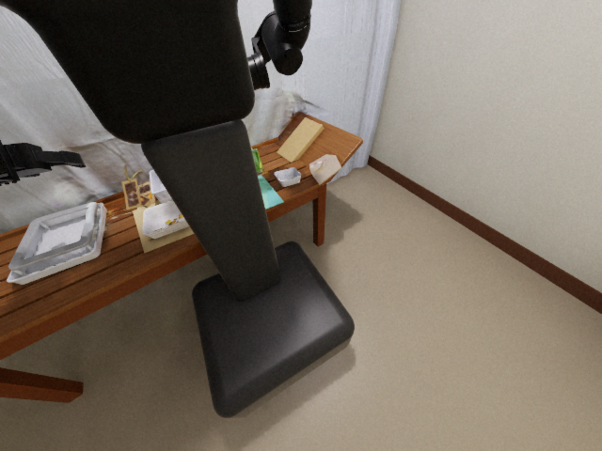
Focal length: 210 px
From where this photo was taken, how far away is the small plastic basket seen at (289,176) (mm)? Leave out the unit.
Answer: 899
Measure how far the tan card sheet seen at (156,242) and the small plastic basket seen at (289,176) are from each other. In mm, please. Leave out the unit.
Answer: 546
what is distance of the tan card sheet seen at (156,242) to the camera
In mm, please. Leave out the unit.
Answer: 688
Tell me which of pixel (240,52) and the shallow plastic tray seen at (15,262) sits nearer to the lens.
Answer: pixel (240,52)
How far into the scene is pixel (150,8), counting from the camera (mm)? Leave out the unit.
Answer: 242
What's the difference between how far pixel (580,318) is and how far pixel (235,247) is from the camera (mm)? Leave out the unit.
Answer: 323
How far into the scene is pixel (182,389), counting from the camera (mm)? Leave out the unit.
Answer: 779
